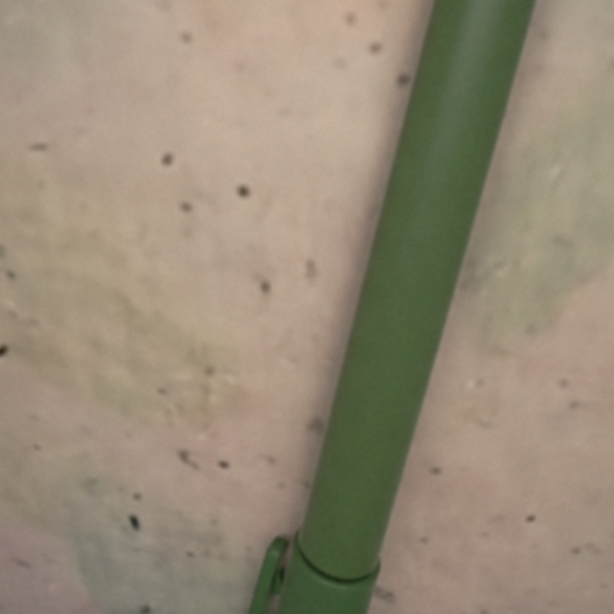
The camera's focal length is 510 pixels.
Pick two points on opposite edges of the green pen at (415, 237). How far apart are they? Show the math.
Physical size: about 1.1 cm
Edge pixels: (375, 226), (466, 251)
Size in the image = sqrt((466 - 375)^2 + (251 - 226)^2) = 94 px
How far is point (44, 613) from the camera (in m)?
0.091
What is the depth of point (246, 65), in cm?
6.2
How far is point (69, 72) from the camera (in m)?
0.064
